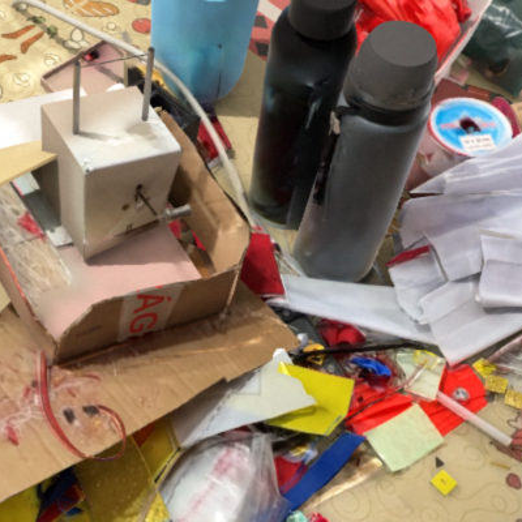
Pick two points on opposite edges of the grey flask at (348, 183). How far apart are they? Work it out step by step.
Physical span: about 7.1 cm
Endpoints: (317, 174), (400, 198)
Apparent span = sqrt((400 - 317)^2 + (198 - 174)^2) = 86 px
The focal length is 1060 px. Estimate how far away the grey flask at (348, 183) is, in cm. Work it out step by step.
Distance = focal length * physical span / apparent span = 1060 * 7.1 / 86 = 87.5 cm
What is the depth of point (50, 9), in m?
1.03
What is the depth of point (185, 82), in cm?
100.4
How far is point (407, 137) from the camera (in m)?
0.78
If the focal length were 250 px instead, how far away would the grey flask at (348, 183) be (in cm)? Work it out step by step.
Distance = focal length * physical span / apparent span = 250 * 7.1 / 86 = 20.6 cm
